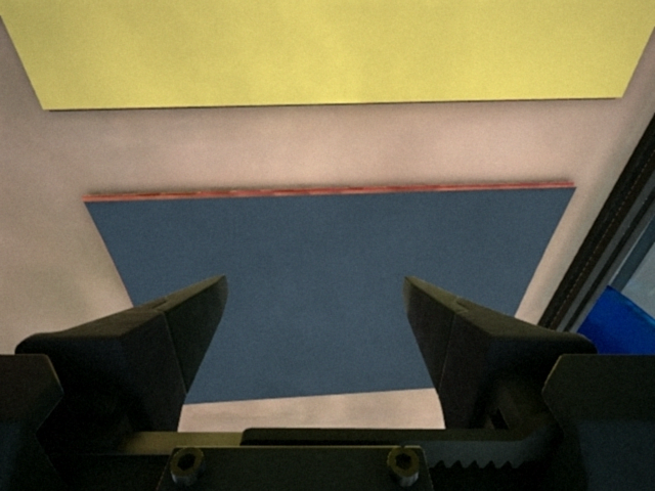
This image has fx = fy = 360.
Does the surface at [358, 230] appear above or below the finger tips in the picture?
The surface at [358, 230] appears above the finger tips in the picture.
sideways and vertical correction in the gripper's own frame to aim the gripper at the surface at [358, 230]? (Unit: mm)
In the end effector's frame, pointing the fingers straight at the surface at [358, 230] calls for a shift of 27 mm right and 11 mm down.
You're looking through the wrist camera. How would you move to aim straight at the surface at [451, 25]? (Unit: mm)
65 mm right and 105 mm up.
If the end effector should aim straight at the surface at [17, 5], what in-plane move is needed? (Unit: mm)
Move the gripper 127 mm left and 111 mm up.
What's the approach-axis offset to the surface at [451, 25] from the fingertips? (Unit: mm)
Estimated 62 mm.
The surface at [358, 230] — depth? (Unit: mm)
238 mm.
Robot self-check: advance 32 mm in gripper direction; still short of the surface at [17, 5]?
yes
